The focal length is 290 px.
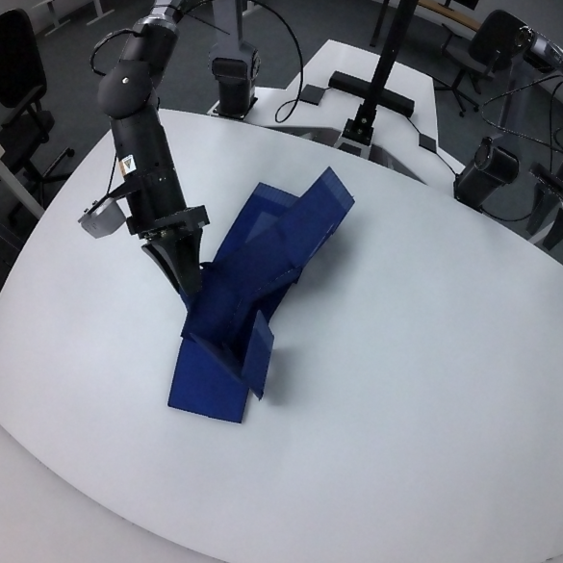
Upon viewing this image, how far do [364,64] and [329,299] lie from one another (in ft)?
2.91

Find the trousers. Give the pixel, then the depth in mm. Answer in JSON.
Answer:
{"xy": [232, 302], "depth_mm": 371}

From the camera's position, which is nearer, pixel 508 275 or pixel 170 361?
pixel 170 361

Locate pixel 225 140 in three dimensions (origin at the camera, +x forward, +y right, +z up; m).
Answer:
(0.568, -0.119, 0.301)

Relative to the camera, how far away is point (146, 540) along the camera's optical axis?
27.6cm

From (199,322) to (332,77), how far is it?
757 mm

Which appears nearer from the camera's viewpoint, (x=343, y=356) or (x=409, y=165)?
(x=343, y=356)

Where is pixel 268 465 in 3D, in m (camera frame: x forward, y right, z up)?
(0.356, -0.018, -0.259)

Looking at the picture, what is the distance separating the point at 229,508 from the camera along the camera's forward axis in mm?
325

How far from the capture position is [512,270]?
0.51 meters

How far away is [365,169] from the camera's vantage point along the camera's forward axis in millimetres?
567

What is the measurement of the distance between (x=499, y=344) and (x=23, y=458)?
35.19 inches

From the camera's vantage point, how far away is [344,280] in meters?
0.47

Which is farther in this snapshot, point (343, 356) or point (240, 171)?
point (240, 171)

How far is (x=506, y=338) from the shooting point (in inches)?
17.84

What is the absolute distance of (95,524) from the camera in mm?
252

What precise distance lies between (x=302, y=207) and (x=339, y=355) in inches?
8.76

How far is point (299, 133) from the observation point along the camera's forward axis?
66.1cm
